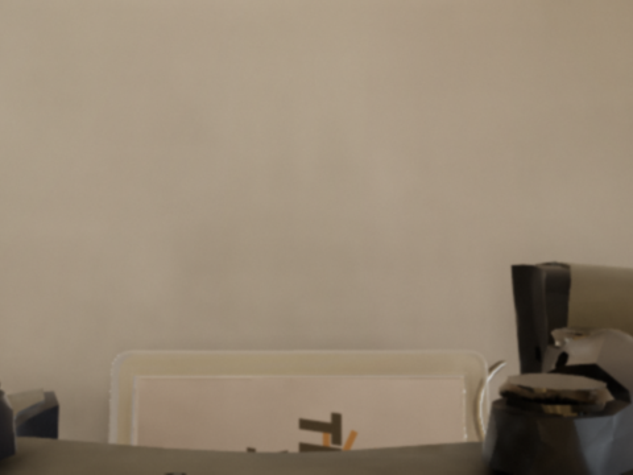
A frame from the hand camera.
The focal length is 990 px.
> How much distance separates the camera from pixel (550, 364)? Give it in inches. Round it.
4 in.
> Checking: how far is the keychain located at (203, 363) from my camera right now? Give it in inches. Round it.
6 in.
> Depth of pixel (405, 453) from the viewer? Give it in inches. Round it.
3 in.
> Tell me if pixel (50, 408) is beyond 3 in from the camera. Answer yes or no.
Yes.
> Range to pixel (360, 474)? Give it in inches. Round it.
3 in.
